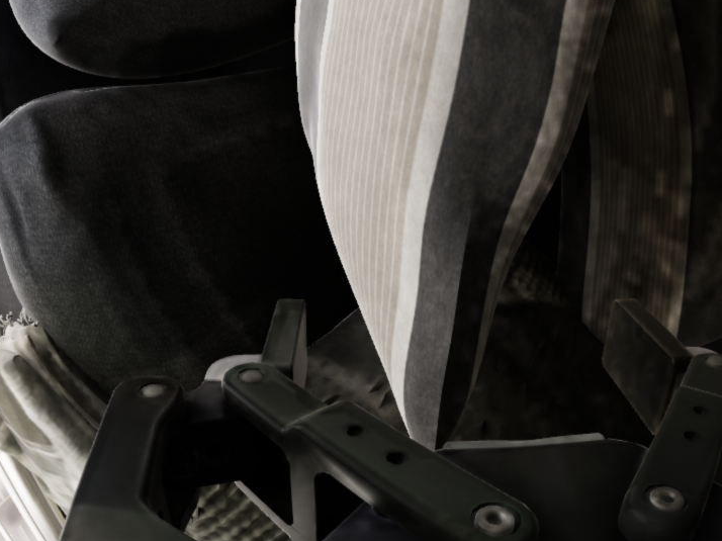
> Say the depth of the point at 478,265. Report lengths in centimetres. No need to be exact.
25 centimeters
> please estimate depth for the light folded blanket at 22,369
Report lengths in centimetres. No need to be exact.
40 centimeters
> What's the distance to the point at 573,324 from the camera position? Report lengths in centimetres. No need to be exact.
53 centimeters
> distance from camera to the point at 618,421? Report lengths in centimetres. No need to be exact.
51 centimeters
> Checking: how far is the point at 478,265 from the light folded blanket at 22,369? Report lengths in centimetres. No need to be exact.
36 centimeters
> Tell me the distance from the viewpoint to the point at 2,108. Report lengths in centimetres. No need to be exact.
43 centimeters
